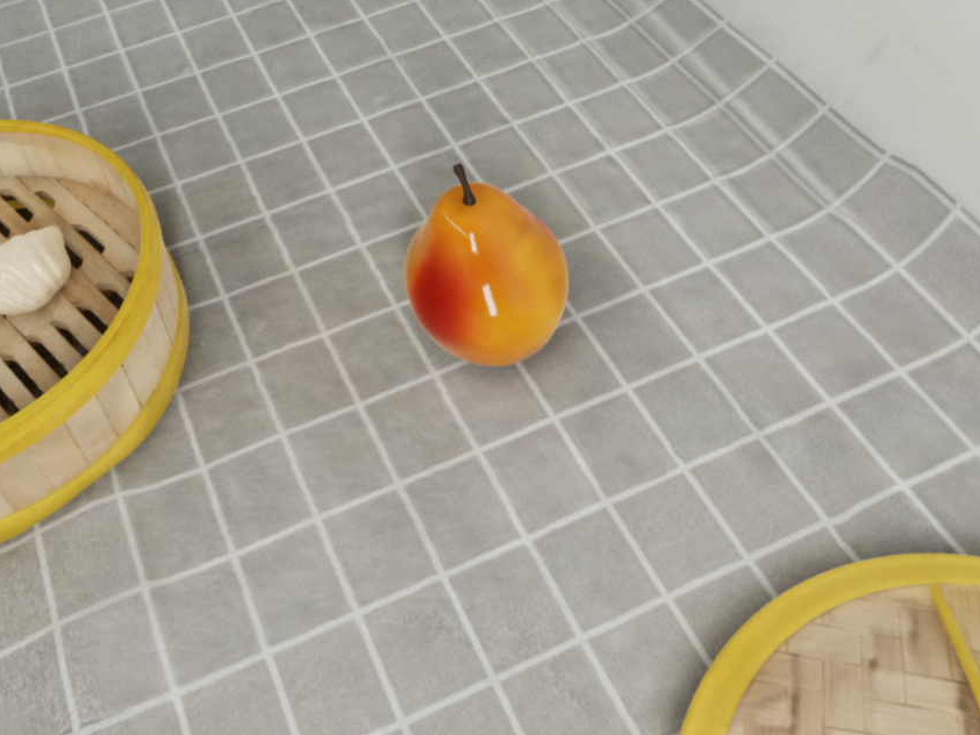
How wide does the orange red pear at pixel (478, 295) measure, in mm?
Somewhere near 78 mm.
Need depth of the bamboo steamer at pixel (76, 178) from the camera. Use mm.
Approximately 605 mm.
